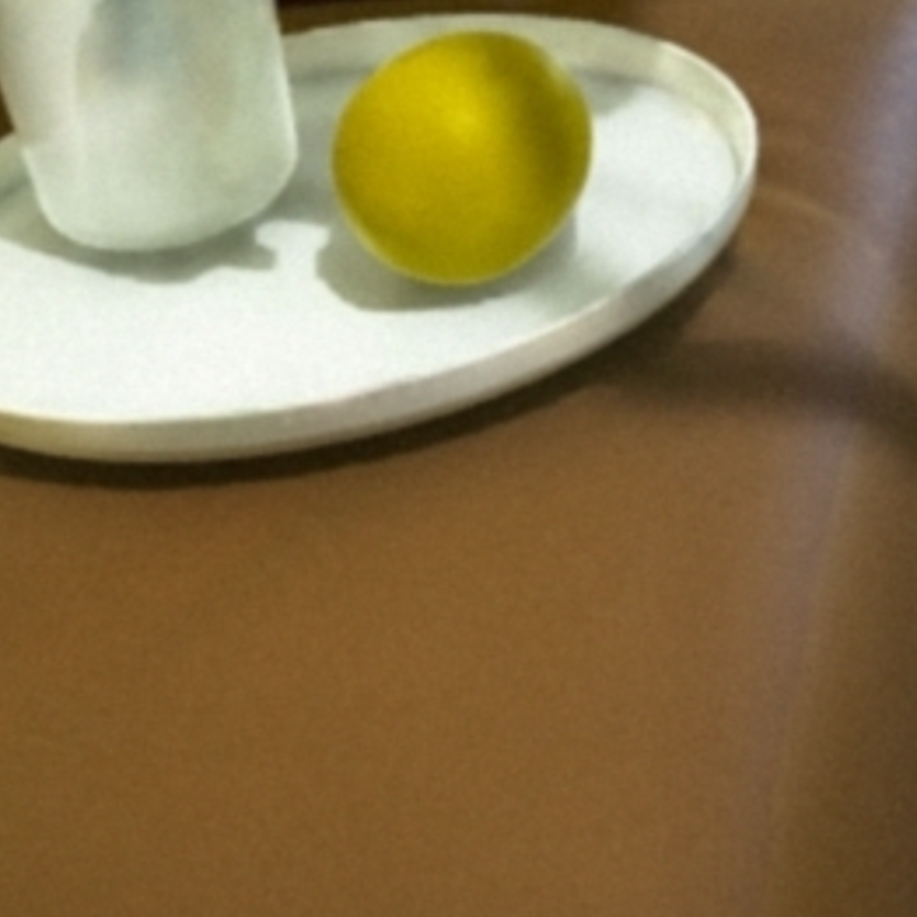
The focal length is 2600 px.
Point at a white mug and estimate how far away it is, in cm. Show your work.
Pixel: (162, 96)
Edge pixels: (0, 93), (276, 24)
Span in pixels = sqrt((276 - 0)^2 + (93 - 24)^2) = 284 px
True span: about 8.4 cm
Distance = focal length * true span / span in pixels = 2600 * 8.4 / 284 = 76.9 cm
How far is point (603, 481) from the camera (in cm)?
63.9
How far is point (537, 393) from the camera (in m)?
0.675
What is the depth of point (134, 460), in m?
0.661
